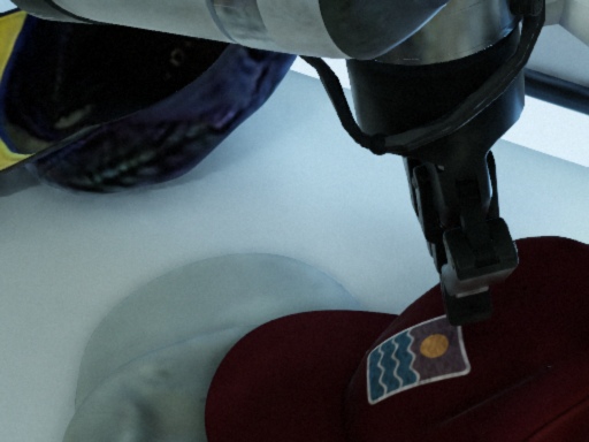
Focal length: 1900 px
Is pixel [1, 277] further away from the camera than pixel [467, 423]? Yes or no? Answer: yes
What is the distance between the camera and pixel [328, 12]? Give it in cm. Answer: approx. 64.2 centimeters
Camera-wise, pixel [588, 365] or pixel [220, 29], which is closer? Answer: pixel [220, 29]
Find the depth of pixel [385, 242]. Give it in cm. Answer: approx. 110.3 centimeters
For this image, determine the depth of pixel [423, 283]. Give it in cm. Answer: approx. 107.5 centimeters
